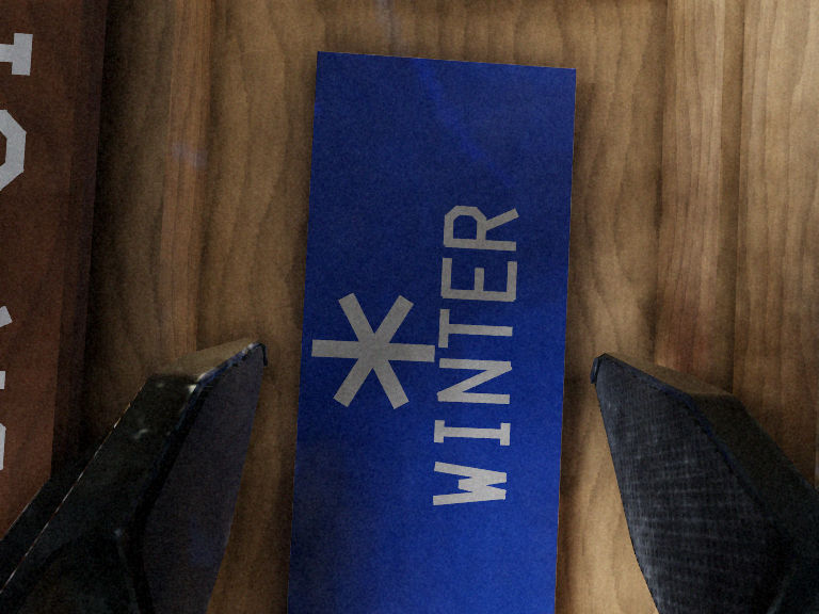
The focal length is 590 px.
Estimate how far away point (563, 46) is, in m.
0.114
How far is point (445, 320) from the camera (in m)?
0.106
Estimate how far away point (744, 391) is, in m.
0.090
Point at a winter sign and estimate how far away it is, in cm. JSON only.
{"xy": [458, 291], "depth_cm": 10.6}
